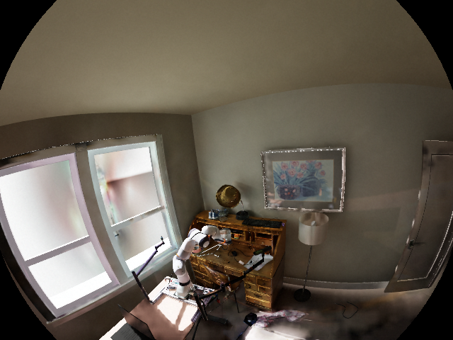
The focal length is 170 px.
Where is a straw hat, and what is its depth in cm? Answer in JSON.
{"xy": [233, 197], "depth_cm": 186.4}
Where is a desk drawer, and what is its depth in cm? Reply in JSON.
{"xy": [204, 278], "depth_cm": 202.8}
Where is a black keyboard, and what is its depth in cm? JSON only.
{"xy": [274, 224], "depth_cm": 171.0}
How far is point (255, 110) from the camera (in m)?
1.800
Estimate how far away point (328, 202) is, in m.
1.525
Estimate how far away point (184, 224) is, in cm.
215.5
